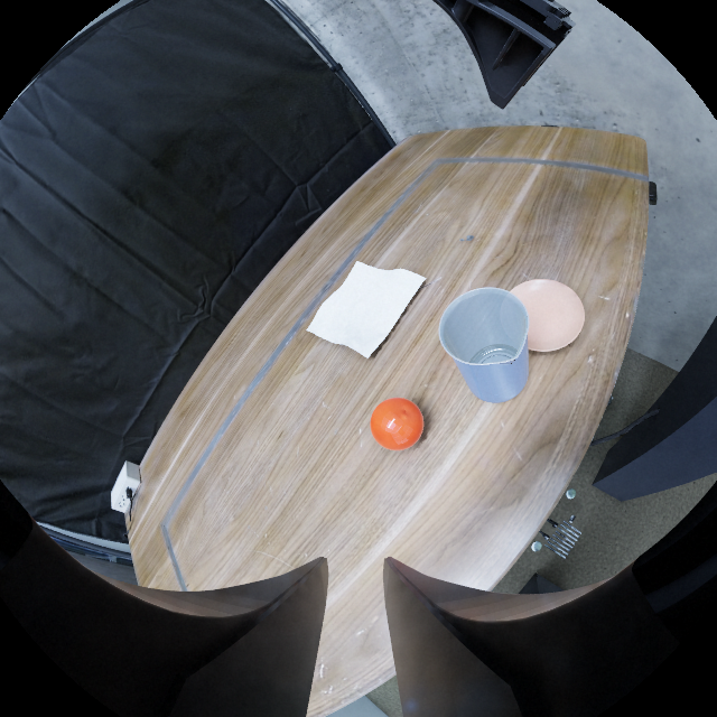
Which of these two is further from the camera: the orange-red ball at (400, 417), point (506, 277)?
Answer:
Point (506, 277).
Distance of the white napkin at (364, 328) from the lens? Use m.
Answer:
Approx. 0.410m.
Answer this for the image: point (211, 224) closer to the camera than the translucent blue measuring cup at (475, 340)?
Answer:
No.
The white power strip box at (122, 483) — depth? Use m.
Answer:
Approx. 0.551m.
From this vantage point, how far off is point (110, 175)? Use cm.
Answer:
Approx. 37.3cm.
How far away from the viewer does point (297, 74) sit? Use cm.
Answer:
Approx. 53.9cm.
